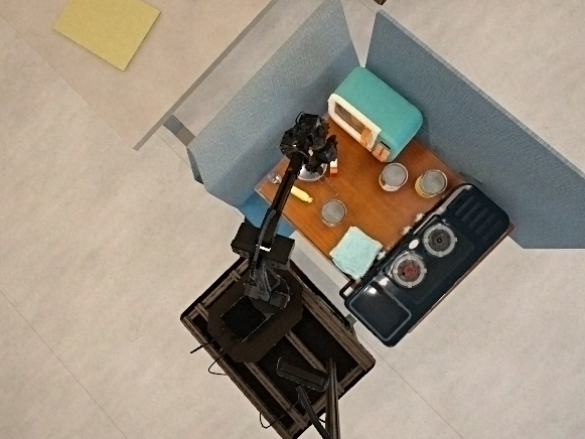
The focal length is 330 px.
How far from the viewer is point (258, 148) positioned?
968 mm

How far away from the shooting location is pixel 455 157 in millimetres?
880

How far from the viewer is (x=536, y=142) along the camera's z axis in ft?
2.028

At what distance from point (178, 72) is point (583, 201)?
3.437ft

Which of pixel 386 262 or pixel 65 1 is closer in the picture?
pixel 386 262

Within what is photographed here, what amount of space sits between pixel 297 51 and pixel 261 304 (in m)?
0.665

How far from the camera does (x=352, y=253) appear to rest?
92.4 centimetres

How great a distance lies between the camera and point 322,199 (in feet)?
3.140

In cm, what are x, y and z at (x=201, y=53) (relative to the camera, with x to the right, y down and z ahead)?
(-26.7, -48.7, 100.4)

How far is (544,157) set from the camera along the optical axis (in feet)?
2.075

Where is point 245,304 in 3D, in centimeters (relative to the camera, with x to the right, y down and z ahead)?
(-12.6, 22.8, 88.0)

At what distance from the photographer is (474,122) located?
2.320ft

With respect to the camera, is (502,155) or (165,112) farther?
(165,112)

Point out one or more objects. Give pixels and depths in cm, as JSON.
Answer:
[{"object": "pineapple can", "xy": [430, 183], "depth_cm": 88.3}, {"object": "light aqua folded cloth", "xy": [351, 258], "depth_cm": 92.3}, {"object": "black stove", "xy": [390, 295], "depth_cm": 87.1}]

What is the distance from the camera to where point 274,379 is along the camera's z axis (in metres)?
0.965

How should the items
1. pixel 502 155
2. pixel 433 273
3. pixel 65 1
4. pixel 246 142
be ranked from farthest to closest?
pixel 65 1 → pixel 246 142 → pixel 433 273 → pixel 502 155

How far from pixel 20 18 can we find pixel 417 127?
1258 millimetres

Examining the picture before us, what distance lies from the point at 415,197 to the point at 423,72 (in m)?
0.338
